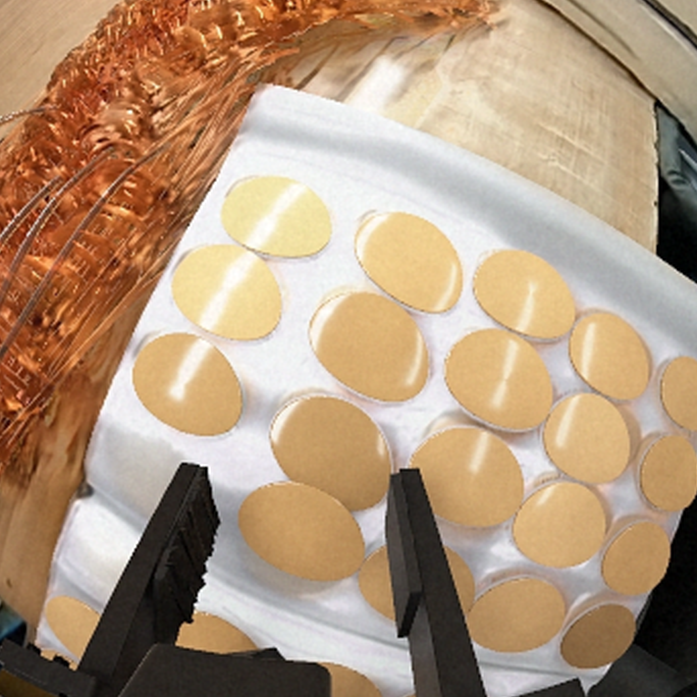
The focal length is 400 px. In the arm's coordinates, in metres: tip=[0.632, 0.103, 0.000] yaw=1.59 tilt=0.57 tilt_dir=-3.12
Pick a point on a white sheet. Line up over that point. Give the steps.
White sheet: at (620, 284)
Where the gripper would land: (300, 497)
Error right in the picture ≈ 0.147 m
Error up in the picture ≈ 0.082 m
Picture right, in the arm's axes = (cos(yaw), sin(yaw)) = (cos(1.59), sin(1.59)) = (-0.019, 1.000)
Picture up, in the arm's axes = (-sin(yaw), cos(yaw)) = (-1.000, -0.019)
Move = error right · picture right + error up · picture up = 0.147 · (-0.019, 1.000) + 0.082 · (-1.000, -0.019) = (-0.085, 0.145) m
Goal = tip + move = (0.632, 0.103) + (-0.085, 0.145) = (0.547, 0.248) m
Distance to move = √((-0.085)² + 0.145²) = 0.168 m
Already lined up (within 0.02 m)? 0.168 ≥ 0.02, so no
